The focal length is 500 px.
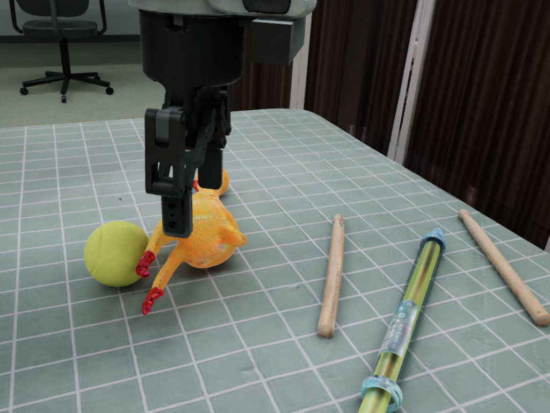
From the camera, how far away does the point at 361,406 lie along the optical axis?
1.236ft

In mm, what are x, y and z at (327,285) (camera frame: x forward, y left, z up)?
(519, -55, -82)

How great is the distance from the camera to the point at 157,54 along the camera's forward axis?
1.121ft

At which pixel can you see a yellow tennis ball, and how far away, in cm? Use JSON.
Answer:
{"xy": [110, 240], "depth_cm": 48.3}

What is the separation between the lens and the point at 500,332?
491 millimetres

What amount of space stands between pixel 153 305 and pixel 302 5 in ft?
1.04

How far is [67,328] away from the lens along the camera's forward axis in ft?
1.50

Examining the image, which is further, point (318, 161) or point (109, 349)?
point (318, 161)

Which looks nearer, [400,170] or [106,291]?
[106,291]

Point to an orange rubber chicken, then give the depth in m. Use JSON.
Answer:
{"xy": [221, 229], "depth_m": 0.530}

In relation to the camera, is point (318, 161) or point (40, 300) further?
point (318, 161)

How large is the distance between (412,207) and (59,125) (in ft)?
2.17

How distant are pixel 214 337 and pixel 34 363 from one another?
152 millimetres

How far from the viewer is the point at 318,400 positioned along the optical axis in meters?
0.40

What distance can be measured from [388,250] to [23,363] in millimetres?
406

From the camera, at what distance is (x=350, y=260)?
1.936ft

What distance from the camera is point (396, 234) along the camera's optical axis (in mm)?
651

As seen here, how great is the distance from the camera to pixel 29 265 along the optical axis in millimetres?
542

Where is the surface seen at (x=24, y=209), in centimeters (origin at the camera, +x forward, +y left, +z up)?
(65.1, 32.6, -0.4)
